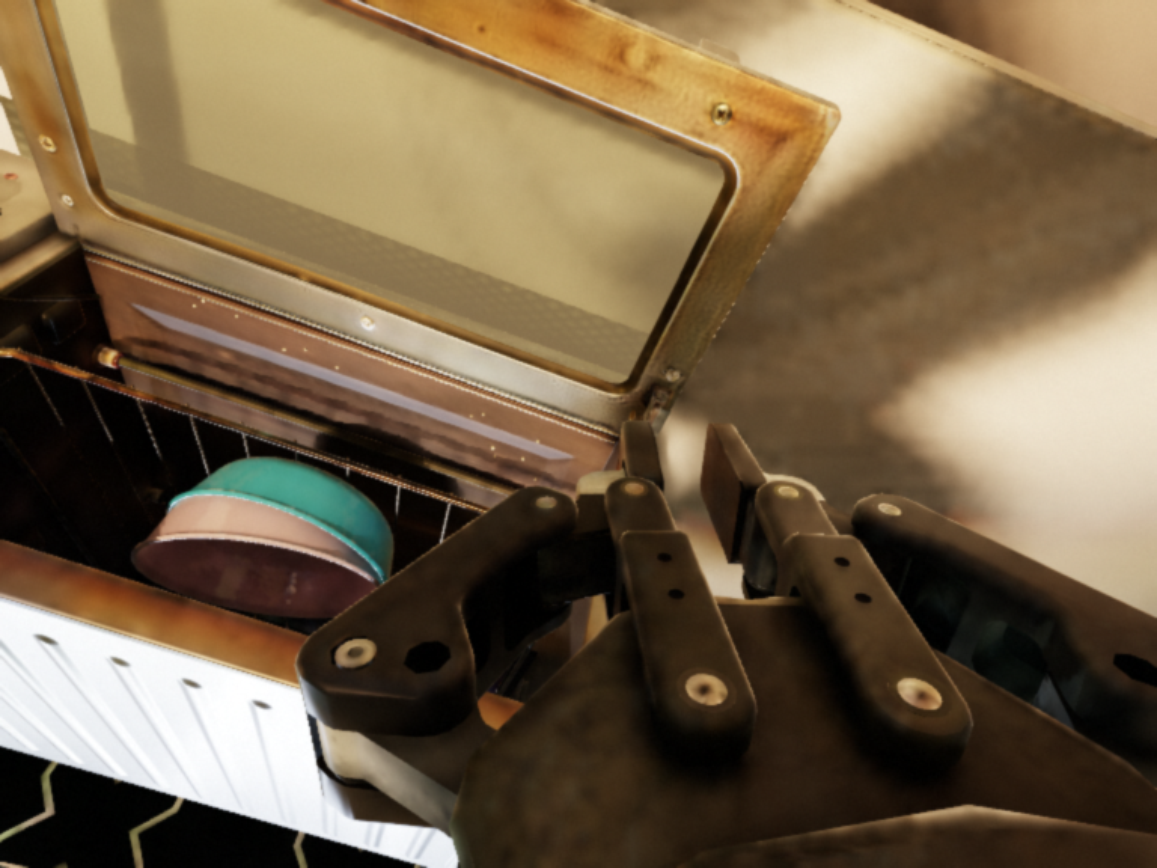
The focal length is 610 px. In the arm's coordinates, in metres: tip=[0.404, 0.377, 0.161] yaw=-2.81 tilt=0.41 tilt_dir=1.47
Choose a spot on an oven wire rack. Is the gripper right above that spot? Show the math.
Oven wire rack: at (91, 378)
Spot straight below the gripper: (695, 227)
Gap right in the picture: about -0.274 m
Gap up in the picture: about -0.071 m
Picture right, in the arm's axes = (cos(yaw), sin(yaw)) = (cos(-2.81), sin(-2.81)) = (-0.946, -0.326)
Picture up, in the arm's axes = (-sin(yaw), cos(yaw)) = (0.326, -0.946)
Move = gap right * picture right + gap up * picture up = -0.274 * (-0.946, -0.326) + (-0.071) * (0.326, -0.946) = (0.236, 0.156) m
Goal = tip + move = (0.404, 0.377) + (0.236, 0.156) = (0.640, 0.533) m
Distance to move = sqrt(0.236^2 + 0.156^2) = 0.283 m
Lined up (within 0.02 m)? 0.283 >= 0.02, so no
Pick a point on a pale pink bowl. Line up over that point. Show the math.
Pale pink bowl: at (255, 535)
Spot straight below the gripper: (695, 227)
Gap right in the picture: about -0.166 m
Gap up in the picture: about -0.096 m
Picture right, in the arm's axes = (cos(yaw), sin(yaw)) = (cos(-2.81), sin(-2.81)) = (-0.946, -0.326)
Picture up, in the arm's axes = (-sin(yaw), cos(yaw)) = (0.326, -0.946)
Move = gap right * picture right + gap up * picture up = -0.166 * (-0.946, -0.326) + (-0.096) * (0.326, -0.946) = (0.126, 0.145) m
Goal = tip + move = (0.404, 0.377) + (0.126, 0.145) = (0.530, 0.522) m
Distance to move = sqrt(0.126^2 + 0.145^2) = 0.192 m
Lined up before the move (within 0.02 m)? 0.192 >= 0.02, so no
